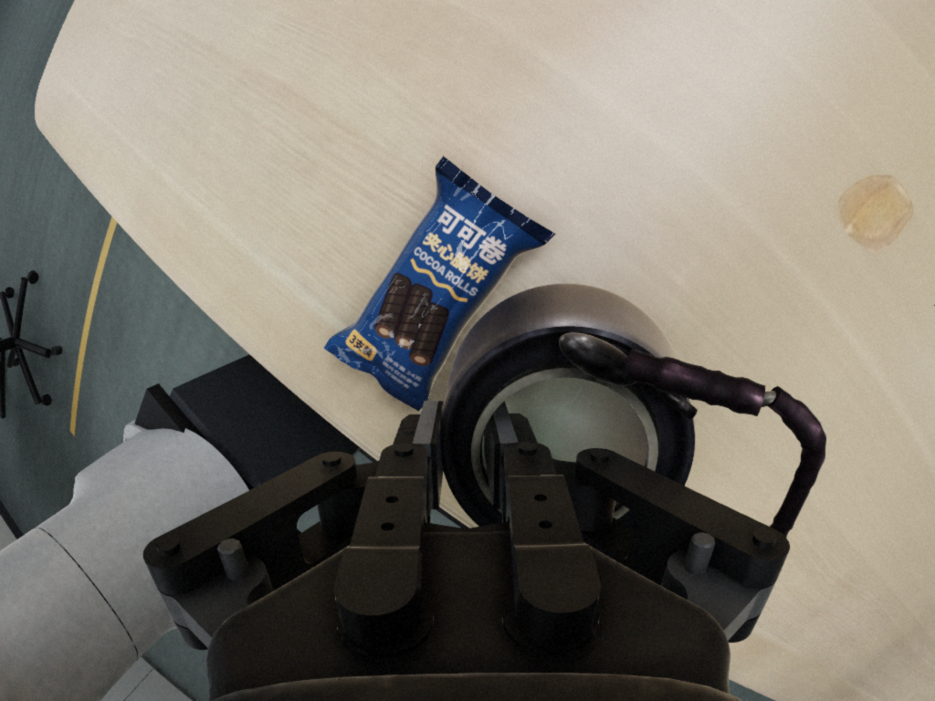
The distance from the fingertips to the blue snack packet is 0.081 m.
